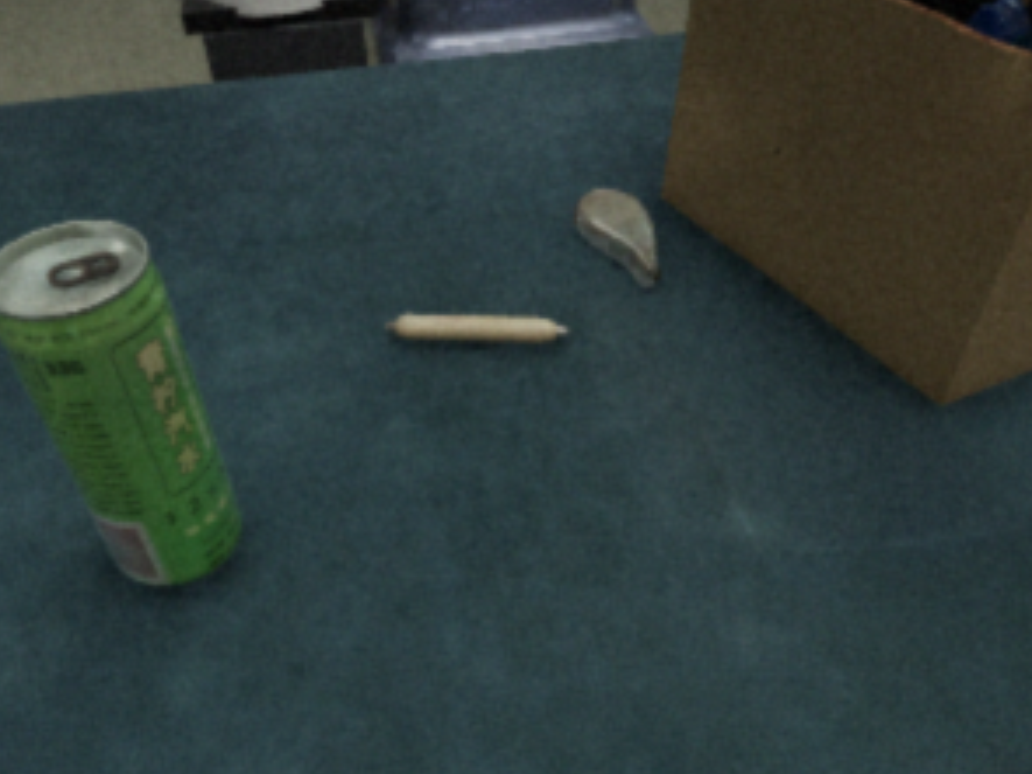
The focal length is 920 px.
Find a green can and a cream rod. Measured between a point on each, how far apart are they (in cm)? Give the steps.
Green can: pixel (75, 274), depth ~ 30.9 cm
Cream rod: pixel (432, 327), depth ~ 49.2 cm
Gap across the image ~ 11.6 cm
Depth gap = 49.2 - 30.9 = 18.3 cm
Distance = sqrt(gap across the image**2 + depth gap**2) = sqrt(11.6**2 + 18.3**2) = 21.7 cm
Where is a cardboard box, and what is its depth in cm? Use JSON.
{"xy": [977, 201], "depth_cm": 38.4}
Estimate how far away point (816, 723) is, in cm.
34.0
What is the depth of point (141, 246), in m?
0.315
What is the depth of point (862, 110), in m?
0.419
